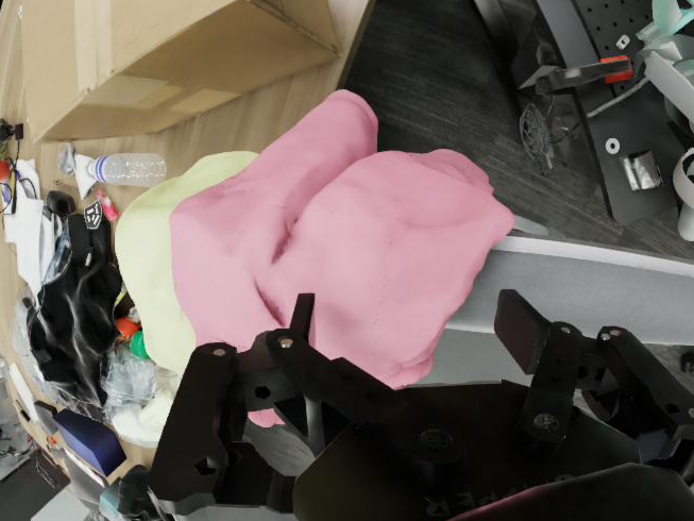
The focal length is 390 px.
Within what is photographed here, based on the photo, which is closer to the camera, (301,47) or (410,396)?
(410,396)

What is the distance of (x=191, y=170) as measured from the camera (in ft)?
1.058

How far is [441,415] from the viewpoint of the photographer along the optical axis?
8.7 cm

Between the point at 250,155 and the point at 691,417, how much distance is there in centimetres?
33.9

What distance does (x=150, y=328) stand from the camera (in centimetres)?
25.6

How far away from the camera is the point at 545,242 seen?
17.3 centimetres

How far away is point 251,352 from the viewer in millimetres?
120

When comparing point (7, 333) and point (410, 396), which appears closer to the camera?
point (410, 396)

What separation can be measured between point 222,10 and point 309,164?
176mm

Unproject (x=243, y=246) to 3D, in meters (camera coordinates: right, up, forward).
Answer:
(-0.050, 0.007, 0.183)

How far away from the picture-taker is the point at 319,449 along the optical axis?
3.76 inches

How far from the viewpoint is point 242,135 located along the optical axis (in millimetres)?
558

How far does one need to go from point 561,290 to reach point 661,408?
10.2cm

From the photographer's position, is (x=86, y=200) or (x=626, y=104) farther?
(x=86, y=200)

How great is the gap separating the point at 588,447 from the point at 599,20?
474 mm

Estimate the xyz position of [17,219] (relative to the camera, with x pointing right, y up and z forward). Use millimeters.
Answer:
(-929, 110, 805)

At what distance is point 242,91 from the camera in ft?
1.717

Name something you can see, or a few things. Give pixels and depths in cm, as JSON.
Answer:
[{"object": "black clothing", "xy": [72, 348], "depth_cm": 72.9}, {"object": "plastic water bottle", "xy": [141, 167], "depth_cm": 56.3}]
